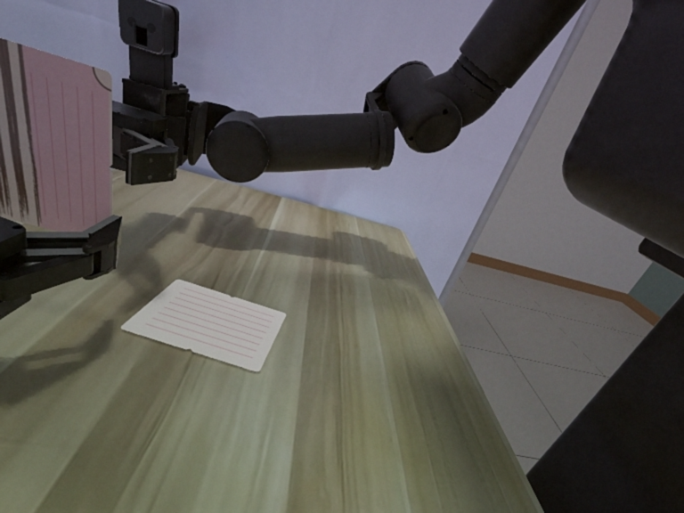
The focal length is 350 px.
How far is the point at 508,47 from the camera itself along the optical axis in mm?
394

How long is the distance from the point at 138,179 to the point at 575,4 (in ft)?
1.540

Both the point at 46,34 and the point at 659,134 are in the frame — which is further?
the point at 46,34

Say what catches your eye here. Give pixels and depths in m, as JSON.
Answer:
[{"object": "card", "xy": [203, 314], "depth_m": 0.369}]

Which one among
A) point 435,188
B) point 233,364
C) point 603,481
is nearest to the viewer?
point 233,364

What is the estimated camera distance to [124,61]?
563 millimetres

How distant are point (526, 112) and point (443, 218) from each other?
274 millimetres

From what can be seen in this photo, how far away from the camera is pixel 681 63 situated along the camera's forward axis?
194 millimetres

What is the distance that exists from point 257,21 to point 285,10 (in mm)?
55

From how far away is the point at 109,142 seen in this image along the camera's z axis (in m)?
0.257

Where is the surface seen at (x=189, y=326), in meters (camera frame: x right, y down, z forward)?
(-0.154, 0.070, 0.348)

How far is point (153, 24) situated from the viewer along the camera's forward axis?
33.2cm

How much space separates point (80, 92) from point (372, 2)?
0.571 meters

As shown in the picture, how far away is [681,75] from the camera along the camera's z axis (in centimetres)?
19.3

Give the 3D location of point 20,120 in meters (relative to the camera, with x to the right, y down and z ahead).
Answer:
(-0.233, -0.098, 0.251)

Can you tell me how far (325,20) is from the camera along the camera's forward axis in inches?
25.13

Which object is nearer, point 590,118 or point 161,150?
point 590,118

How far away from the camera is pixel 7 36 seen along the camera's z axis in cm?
34.3
